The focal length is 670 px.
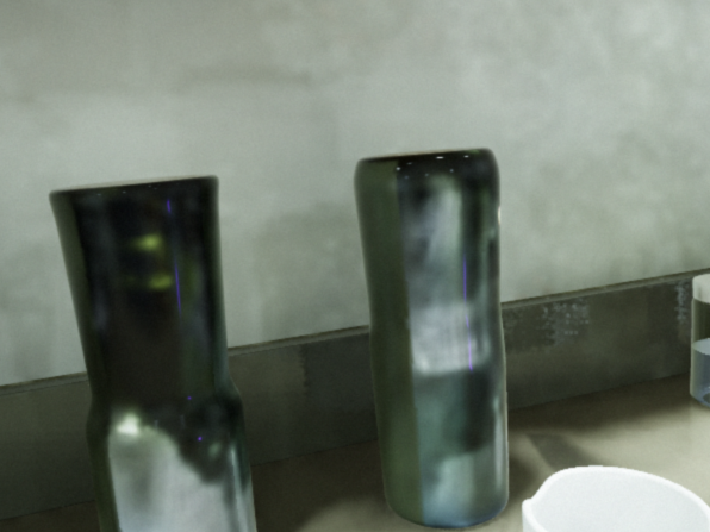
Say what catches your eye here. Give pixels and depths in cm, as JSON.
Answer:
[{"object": "tall dark container", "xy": [173, 380], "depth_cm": 38.2}]

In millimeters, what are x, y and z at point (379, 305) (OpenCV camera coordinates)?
(16, 26, 451)

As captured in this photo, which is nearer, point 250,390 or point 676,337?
point 250,390

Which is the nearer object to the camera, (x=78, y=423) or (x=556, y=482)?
(x=556, y=482)

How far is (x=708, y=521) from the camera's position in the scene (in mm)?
296

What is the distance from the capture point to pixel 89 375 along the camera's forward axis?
15.49 inches

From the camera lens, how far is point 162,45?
1.713ft

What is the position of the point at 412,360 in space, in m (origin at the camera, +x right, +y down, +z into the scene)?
(0.037, 0.061, 0.441)

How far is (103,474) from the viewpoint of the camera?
39.1cm

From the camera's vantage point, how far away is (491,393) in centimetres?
45.2

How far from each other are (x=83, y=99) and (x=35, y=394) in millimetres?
232

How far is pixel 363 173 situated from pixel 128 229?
0.156 metres

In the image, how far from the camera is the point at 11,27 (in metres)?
0.485

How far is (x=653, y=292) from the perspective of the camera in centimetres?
68.5

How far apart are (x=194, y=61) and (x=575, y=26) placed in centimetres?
36.2

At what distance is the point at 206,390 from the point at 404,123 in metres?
0.315

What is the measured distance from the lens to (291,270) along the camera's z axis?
585mm
